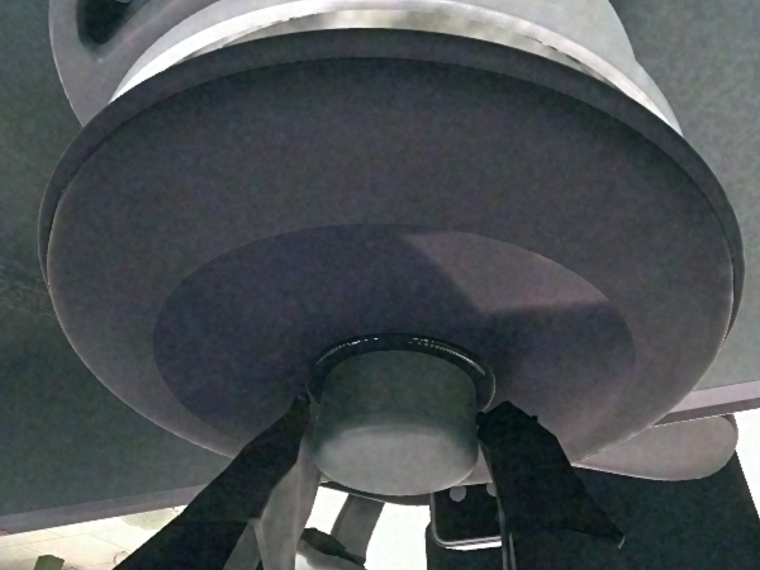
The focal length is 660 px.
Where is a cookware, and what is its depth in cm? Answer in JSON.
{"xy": [245, 212], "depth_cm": 8.2}
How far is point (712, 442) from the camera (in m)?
0.53
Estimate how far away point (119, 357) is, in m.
0.11
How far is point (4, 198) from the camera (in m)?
0.19
